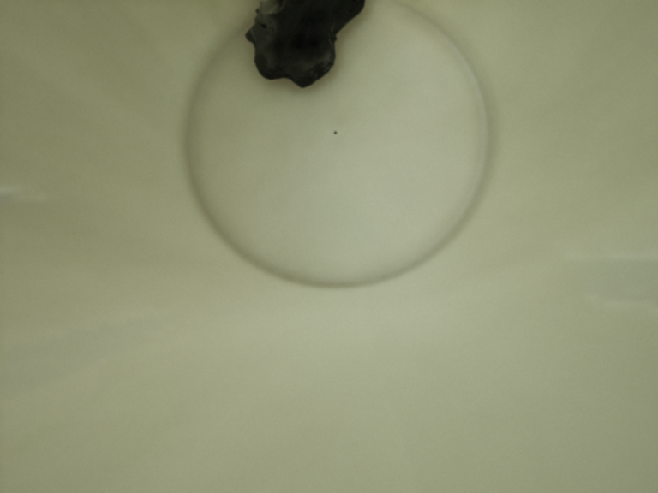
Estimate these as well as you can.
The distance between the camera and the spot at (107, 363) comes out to 0.055 metres.
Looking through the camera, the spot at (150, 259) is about 0.128 metres away.
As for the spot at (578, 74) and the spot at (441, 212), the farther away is the spot at (441, 212).
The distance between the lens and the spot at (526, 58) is 0.195 metres.
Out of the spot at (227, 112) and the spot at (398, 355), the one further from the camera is the spot at (227, 112).
